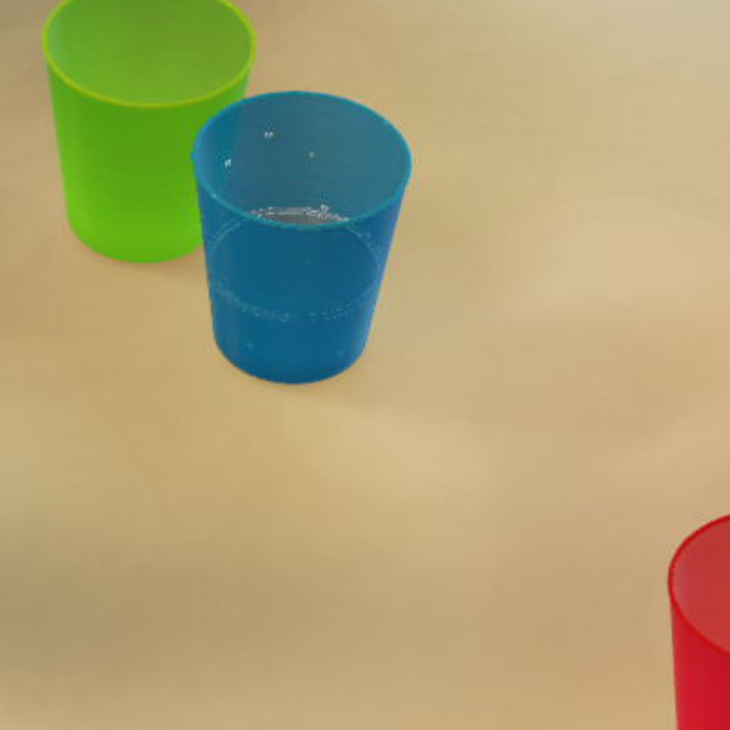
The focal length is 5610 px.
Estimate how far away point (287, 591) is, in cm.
186.0
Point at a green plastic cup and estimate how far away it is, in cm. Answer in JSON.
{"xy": [129, 202], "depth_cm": 196.5}
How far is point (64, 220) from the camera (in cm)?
200.8
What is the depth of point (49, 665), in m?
1.828
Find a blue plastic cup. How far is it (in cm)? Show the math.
Location: (305, 253)
Edges: (245, 373), (319, 92)
Size in the image = √((319 - 245)² + (373 - 92)²) = 291 px
Actual size ≈ 10.0 cm
Distance from the camera = focal length × actual size / size in the image = 5610 × 10.0 / 291 = 192.8 cm
